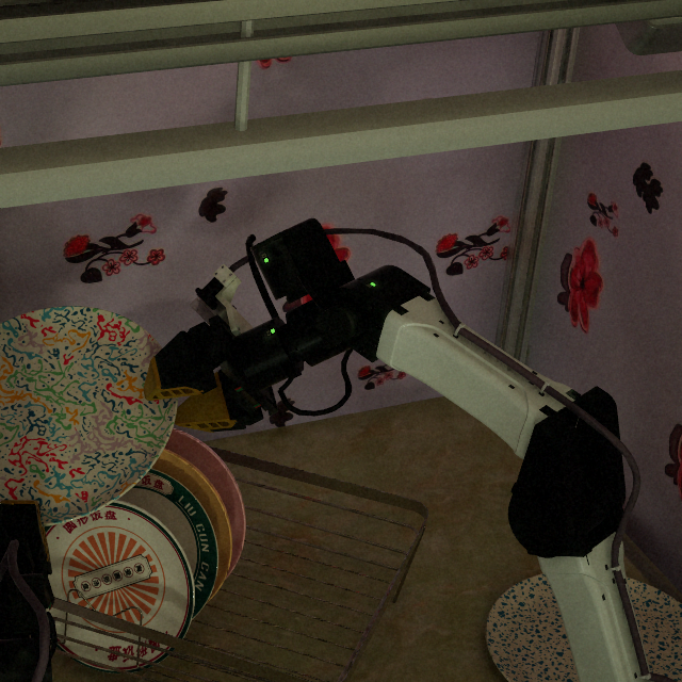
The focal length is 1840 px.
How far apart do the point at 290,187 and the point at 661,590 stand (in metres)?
0.62

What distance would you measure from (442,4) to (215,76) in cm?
118.3

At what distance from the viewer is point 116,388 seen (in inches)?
69.79

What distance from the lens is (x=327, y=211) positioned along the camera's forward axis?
7.056ft

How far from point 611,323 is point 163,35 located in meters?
1.46

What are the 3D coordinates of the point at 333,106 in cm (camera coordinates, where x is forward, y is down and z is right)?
(208.1, -26.6, -0.9)

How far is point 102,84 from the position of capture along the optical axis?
1.94 metres

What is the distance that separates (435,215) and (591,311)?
0.22 meters

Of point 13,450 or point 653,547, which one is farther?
point 653,547

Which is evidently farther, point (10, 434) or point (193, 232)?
point (193, 232)

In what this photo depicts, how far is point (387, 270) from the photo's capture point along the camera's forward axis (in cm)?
166.6

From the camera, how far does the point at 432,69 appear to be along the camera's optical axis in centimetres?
211.3

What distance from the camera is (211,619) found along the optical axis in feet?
6.44

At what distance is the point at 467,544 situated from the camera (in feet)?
6.93

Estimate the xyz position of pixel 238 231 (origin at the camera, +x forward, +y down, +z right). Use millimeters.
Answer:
(2111, -125, -118)

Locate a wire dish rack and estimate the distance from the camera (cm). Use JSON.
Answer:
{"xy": [368, 494], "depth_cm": 199.6}

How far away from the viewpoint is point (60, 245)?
202.0cm

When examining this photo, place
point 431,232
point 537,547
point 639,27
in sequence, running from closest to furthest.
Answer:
point 639,27 → point 537,547 → point 431,232
